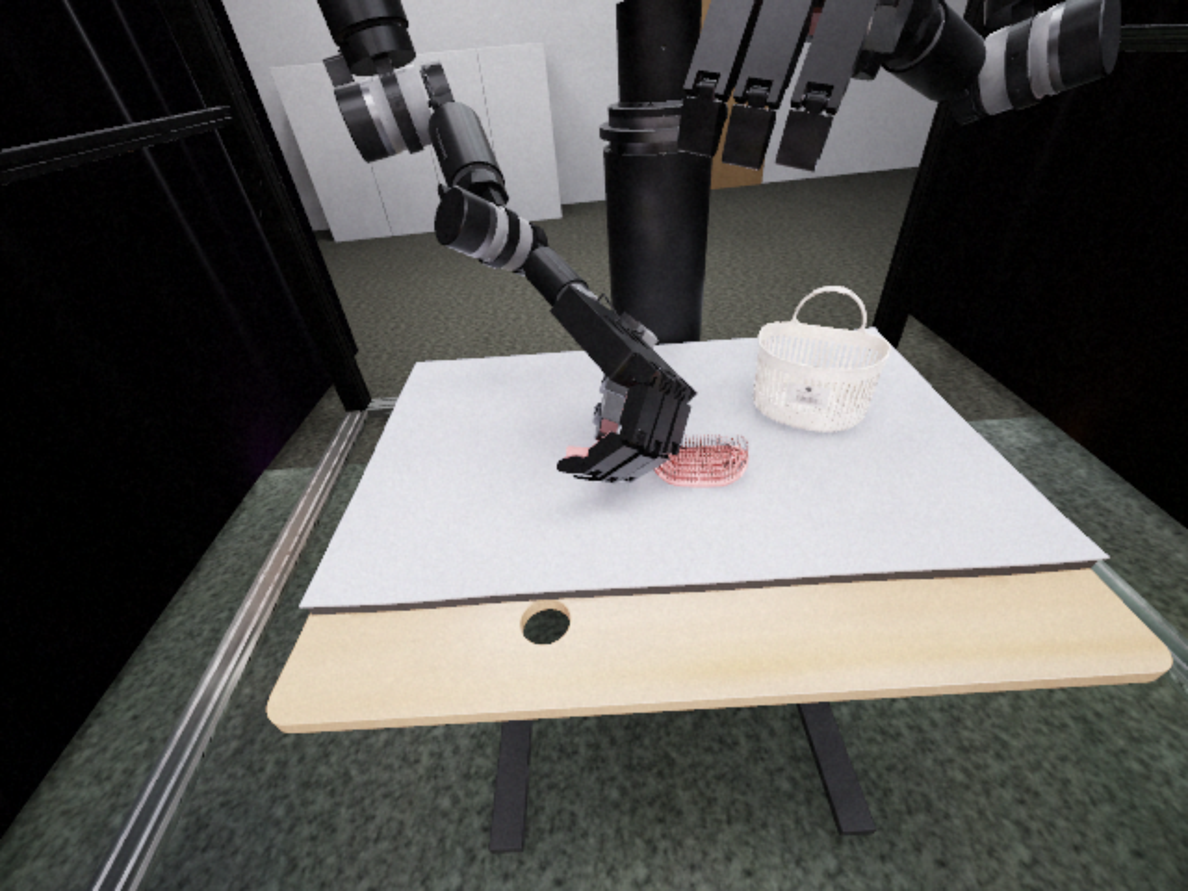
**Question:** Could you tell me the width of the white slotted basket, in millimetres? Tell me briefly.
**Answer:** About 163 mm across.

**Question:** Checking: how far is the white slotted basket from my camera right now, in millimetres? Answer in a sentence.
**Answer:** The white slotted basket sits about 647 mm away.

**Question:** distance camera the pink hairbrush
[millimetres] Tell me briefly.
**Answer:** Close to 614 mm.

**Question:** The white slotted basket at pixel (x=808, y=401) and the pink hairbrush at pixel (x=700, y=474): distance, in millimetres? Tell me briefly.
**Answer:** 173 mm or so.

